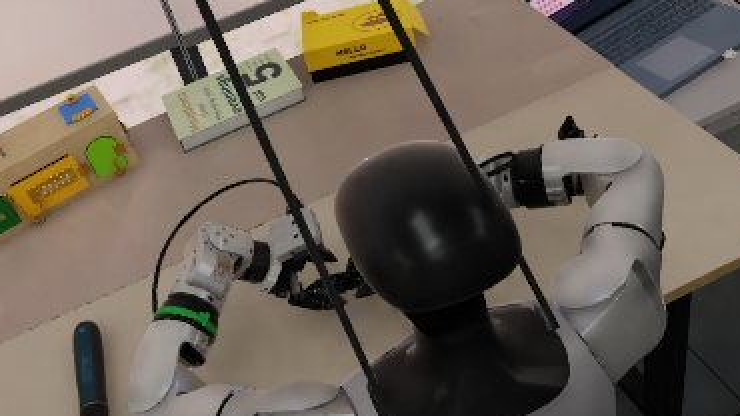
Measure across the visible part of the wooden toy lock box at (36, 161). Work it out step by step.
True size ≈ 16.8 cm
Edges: (15, 126), (63, 206)
Apparent size = √((63 - 15)² + (206 - 126)²) = 93 px
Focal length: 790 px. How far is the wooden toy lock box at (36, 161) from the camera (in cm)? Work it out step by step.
Depth = focal length × true size / apparent size = 790 × 16.8 / 93 = 142.7 cm
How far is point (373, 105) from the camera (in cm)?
140.5
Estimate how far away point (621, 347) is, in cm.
62.7
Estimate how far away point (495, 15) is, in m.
1.519
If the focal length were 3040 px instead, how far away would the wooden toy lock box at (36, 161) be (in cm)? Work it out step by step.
Depth = focal length × true size / apparent size = 3040 × 16.8 / 93 = 549.2 cm
